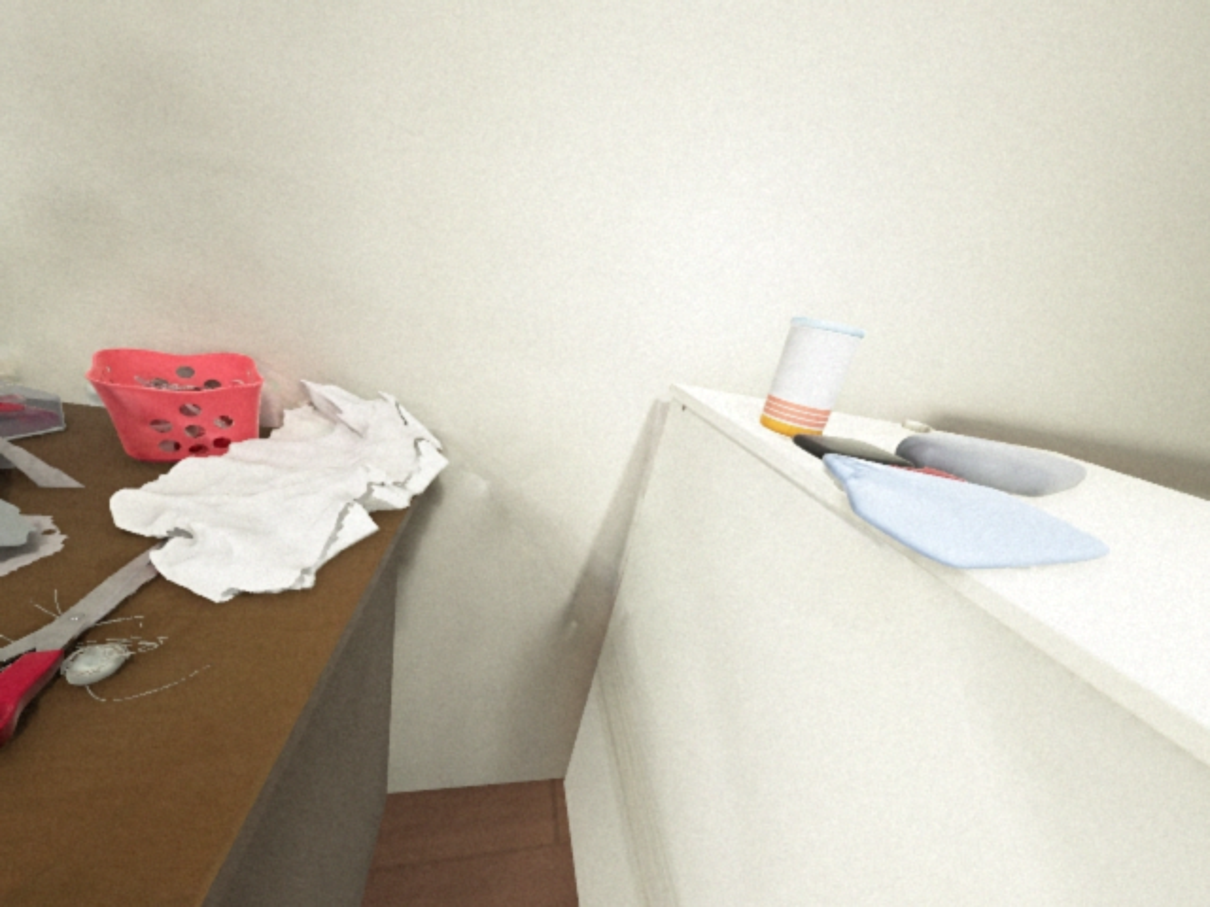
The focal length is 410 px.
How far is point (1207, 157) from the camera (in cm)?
66.6
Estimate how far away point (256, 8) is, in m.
0.39
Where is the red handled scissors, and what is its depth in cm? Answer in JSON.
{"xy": [25, 669], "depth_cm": 19.7}
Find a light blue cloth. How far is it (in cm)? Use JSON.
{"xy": [883, 501], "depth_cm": 24.6}
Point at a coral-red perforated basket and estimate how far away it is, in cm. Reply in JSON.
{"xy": [163, 403], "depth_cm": 37.0}
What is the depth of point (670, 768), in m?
0.48
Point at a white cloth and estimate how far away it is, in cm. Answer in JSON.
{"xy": [305, 473], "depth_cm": 39.2}
